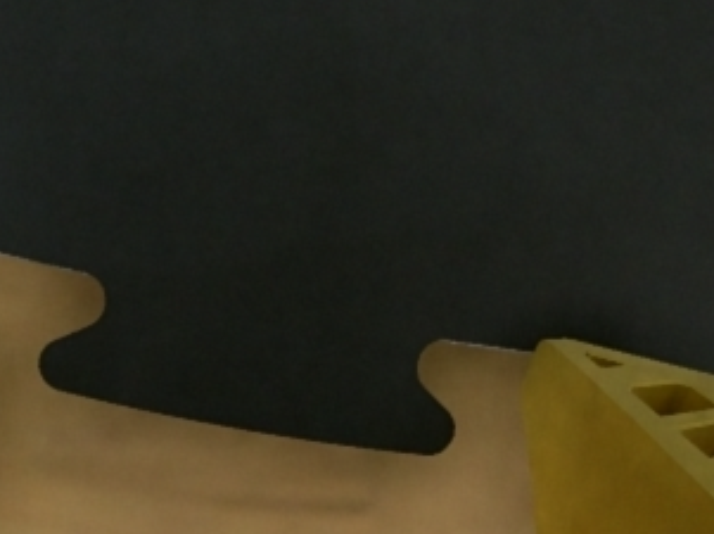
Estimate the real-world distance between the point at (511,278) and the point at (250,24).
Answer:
around 6.2 centimeters
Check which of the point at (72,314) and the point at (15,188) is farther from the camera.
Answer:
the point at (72,314)
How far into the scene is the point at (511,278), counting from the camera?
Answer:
around 10.5 centimeters
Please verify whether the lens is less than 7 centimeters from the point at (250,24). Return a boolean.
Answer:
false
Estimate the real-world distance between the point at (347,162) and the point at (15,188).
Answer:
around 5.4 centimeters
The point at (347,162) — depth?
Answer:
around 10.0 centimeters
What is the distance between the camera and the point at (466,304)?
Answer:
around 10.2 centimeters
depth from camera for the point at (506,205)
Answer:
around 10.6 centimeters
